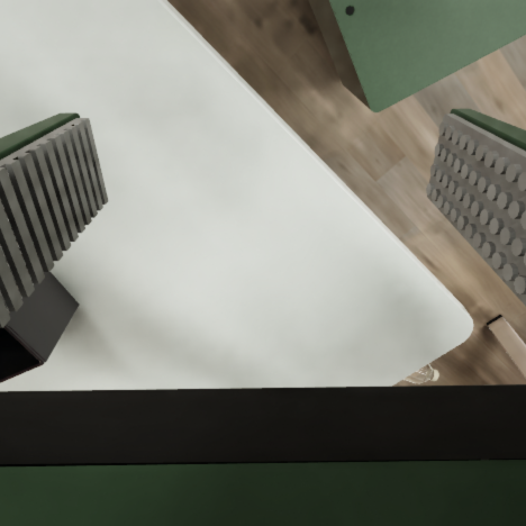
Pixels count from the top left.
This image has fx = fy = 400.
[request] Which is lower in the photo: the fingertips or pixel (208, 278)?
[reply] Pixel (208, 278) is lower in the photo.
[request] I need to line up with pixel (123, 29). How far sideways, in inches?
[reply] Estimate: 2.7 inches to the left.
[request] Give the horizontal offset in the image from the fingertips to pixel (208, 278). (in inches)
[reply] Probably 1.5 inches to the left.
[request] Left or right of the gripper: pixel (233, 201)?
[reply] Should be left.
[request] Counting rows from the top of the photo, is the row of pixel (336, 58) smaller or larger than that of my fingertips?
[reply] The row number is smaller for pixel (336, 58).
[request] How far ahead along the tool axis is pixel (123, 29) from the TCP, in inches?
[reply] 4.2 inches or so.
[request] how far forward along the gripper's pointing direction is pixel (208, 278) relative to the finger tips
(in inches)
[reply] Close to 4.2 inches.
